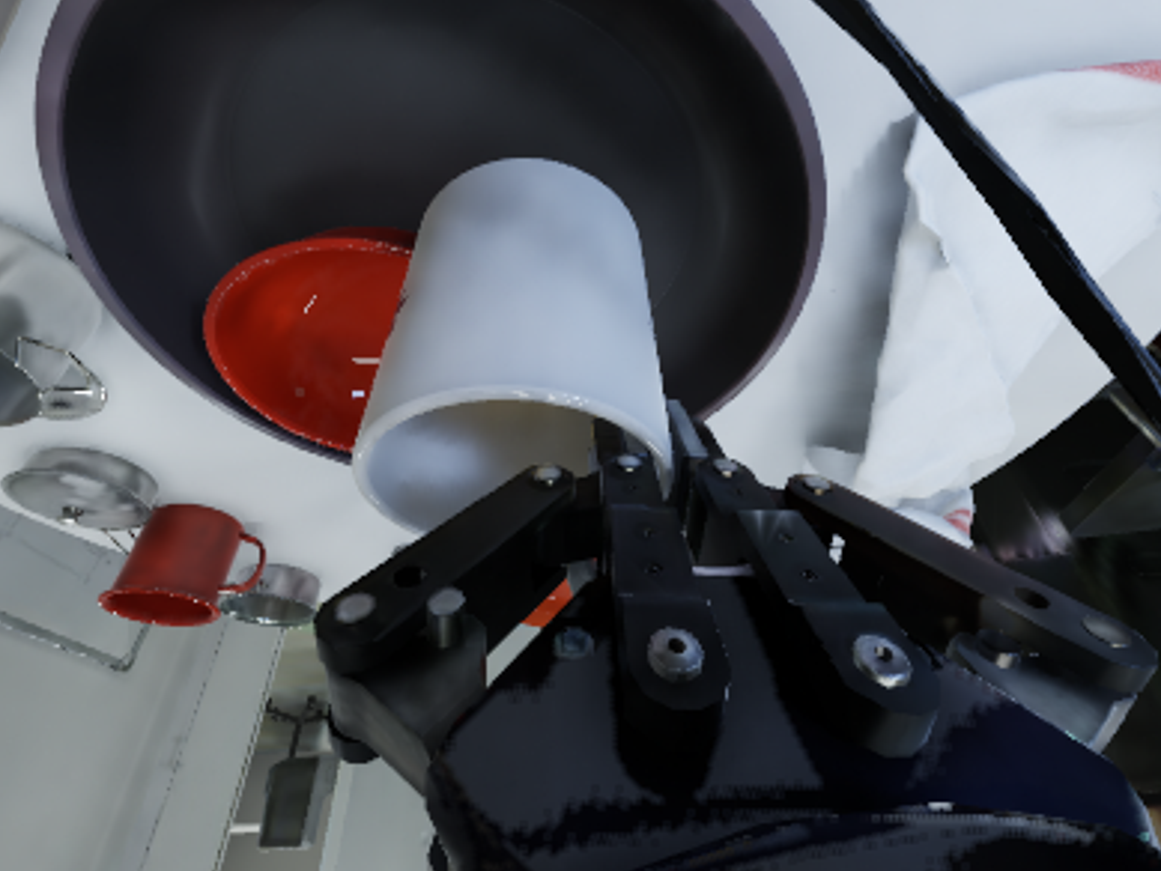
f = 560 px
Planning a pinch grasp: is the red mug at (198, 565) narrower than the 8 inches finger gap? yes
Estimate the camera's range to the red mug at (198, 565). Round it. 19 inches
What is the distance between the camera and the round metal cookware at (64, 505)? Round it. 17 inches
